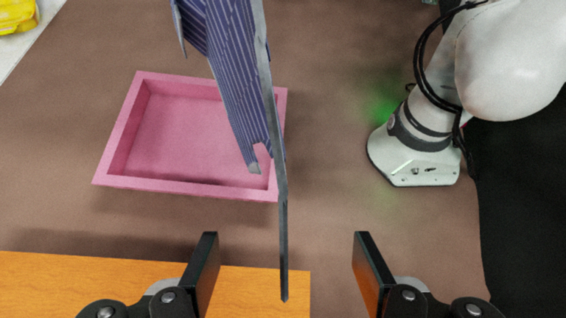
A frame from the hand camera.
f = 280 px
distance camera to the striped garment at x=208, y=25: 38.8 cm
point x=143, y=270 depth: 46.4 cm
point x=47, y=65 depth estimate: 72.9 cm
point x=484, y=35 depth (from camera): 34.1 cm
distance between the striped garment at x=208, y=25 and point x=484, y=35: 35.4 cm
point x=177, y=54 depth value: 78.3 cm
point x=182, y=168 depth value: 63.1 cm
